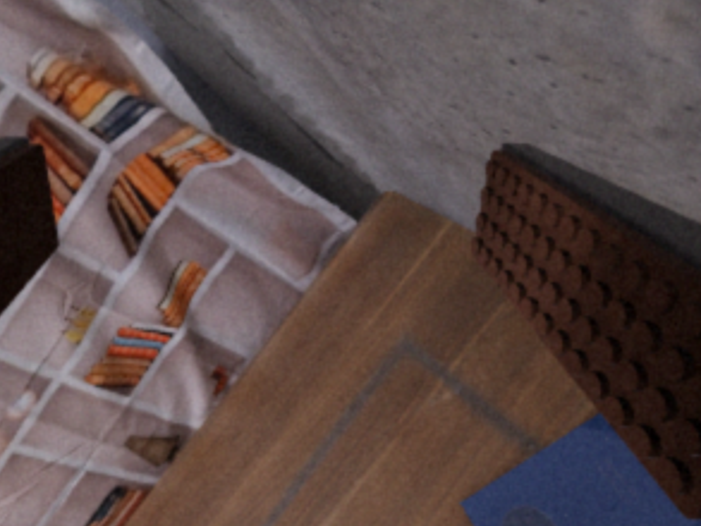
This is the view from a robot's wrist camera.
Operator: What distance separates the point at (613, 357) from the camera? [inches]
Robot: 2.5
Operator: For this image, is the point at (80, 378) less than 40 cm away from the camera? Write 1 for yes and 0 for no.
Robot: 0
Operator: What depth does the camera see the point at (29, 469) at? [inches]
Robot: 34.4
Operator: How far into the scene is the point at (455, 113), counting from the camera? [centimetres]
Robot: 55.5
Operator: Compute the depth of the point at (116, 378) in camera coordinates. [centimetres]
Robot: 91.2
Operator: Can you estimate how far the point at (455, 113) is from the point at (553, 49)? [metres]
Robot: 0.195
